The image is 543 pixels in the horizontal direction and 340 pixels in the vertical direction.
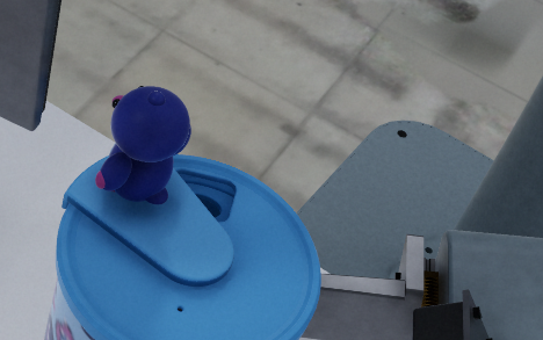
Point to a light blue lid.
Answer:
(142, 286)

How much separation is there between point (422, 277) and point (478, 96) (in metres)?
1.813

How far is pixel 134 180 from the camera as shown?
35.8 centimetres

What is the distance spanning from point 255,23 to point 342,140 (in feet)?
0.969

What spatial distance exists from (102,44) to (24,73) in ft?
6.014

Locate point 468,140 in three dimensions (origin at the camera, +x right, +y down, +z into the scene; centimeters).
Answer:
(33.0, -5.0, 213.7)

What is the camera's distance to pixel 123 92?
79.54 inches

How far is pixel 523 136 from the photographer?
3.850 feet

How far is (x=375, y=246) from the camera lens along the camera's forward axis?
4.754 feet

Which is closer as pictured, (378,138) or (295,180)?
(378,138)

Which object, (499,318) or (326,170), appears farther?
(326,170)

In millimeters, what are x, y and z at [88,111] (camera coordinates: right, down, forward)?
(-291, -92, 1972)

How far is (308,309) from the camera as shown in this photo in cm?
36.4

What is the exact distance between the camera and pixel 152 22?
7.056 ft

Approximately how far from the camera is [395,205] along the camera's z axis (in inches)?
59.03

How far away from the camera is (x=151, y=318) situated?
1.149 feet

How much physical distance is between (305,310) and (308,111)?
5.690 feet

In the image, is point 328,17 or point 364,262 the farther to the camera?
point 328,17
